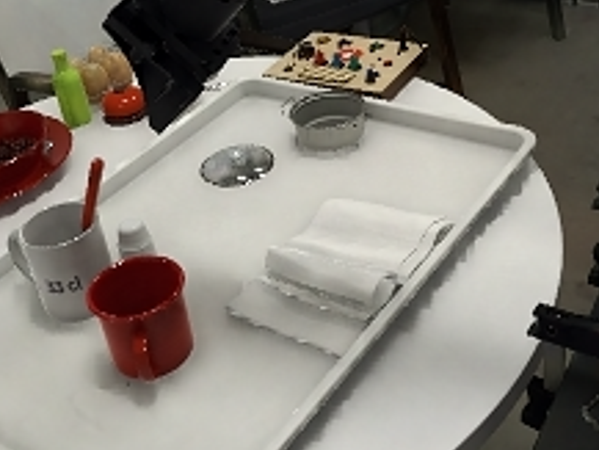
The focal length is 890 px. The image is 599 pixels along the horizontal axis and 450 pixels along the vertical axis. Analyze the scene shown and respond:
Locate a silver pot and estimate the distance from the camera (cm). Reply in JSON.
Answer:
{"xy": [346, 117], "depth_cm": 117.8}

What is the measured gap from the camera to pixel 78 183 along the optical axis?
115.6 cm

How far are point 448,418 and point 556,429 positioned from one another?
0.280 ft

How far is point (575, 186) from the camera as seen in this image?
2239 mm

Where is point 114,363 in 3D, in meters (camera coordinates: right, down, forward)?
(-0.174, 0.127, 0.850)

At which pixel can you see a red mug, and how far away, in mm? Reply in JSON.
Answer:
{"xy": [155, 302], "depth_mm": 889}

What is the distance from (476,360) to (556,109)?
1.87m

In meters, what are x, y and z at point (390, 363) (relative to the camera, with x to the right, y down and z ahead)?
(0.080, 0.121, 0.826)

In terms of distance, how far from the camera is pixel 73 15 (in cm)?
208.9

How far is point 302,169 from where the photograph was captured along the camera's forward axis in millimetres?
1093

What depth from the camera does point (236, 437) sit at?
0.78 metres

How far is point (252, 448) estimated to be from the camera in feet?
2.51

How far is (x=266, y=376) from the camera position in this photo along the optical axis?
82.7cm

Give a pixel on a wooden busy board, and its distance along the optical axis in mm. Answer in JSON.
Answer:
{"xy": [376, 56], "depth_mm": 1265}

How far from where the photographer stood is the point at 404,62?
123.8cm

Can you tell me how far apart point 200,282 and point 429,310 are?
0.24 meters

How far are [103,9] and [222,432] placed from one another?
1583 millimetres

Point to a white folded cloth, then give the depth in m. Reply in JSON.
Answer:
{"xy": [338, 249], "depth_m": 0.916}
